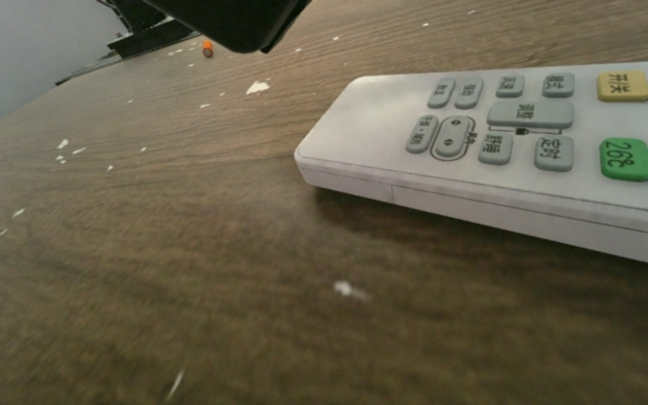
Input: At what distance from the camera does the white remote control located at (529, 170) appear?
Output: roughly 51 mm
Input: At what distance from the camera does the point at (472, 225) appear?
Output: roughly 65 mm
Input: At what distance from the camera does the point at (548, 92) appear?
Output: roughly 62 mm
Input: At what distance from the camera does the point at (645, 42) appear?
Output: roughly 90 mm
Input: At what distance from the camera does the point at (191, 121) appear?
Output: roughly 171 mm
